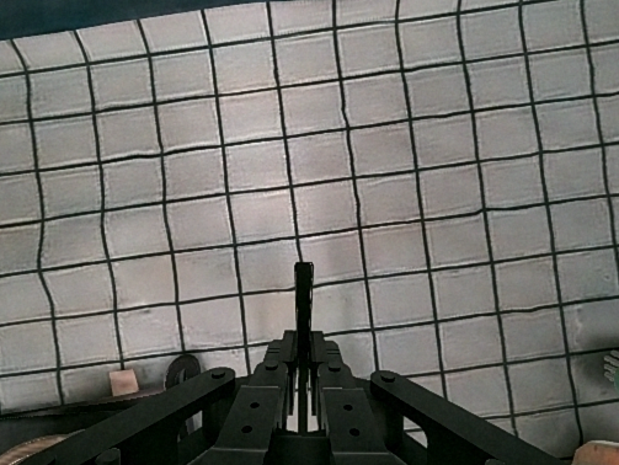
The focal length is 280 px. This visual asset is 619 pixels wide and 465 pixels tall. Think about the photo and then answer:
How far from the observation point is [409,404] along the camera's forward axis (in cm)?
8.7

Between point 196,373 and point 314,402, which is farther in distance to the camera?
point 196,373

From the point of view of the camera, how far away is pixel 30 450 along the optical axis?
0.531 feet

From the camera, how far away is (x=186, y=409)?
8.3cm

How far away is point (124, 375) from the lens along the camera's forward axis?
205 millimetres

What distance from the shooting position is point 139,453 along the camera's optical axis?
0.072 meters

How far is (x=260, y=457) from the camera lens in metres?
0.056

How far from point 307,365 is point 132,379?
0.147 meters

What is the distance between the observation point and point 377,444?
0.210 ft

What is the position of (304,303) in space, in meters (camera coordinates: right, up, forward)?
(-0.003, -0.037, 0.147)

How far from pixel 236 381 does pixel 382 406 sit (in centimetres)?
5.2

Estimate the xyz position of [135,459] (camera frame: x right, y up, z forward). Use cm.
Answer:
(-4.5, -5.8, 7.1)

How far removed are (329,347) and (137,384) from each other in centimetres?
16.4

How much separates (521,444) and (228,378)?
0.084 m

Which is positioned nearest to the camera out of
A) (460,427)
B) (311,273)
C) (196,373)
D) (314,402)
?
(460,427)

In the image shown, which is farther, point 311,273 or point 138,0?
point 138,0

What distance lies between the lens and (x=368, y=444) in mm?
64
